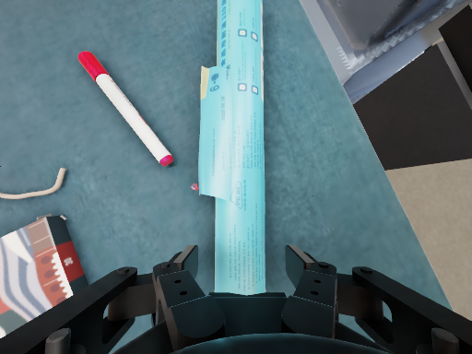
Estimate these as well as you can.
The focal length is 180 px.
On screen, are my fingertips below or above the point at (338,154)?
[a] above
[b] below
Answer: b
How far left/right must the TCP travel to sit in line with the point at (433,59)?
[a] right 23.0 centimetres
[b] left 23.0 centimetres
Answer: a
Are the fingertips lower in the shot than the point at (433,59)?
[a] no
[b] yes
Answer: b
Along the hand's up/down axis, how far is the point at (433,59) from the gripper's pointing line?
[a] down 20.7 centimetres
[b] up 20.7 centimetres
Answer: b
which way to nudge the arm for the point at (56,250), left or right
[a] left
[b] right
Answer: a
